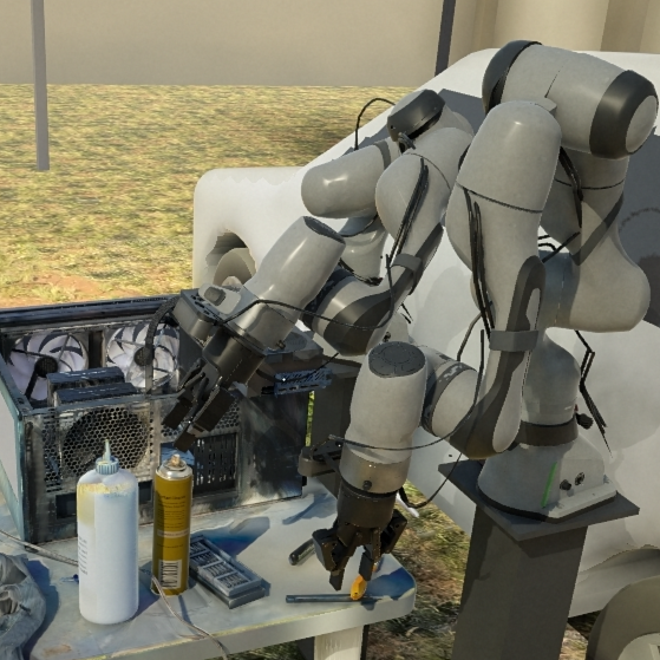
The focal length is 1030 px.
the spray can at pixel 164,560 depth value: 1.45 m
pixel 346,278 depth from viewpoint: 1.44 m
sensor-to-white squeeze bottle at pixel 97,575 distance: 1.37 m
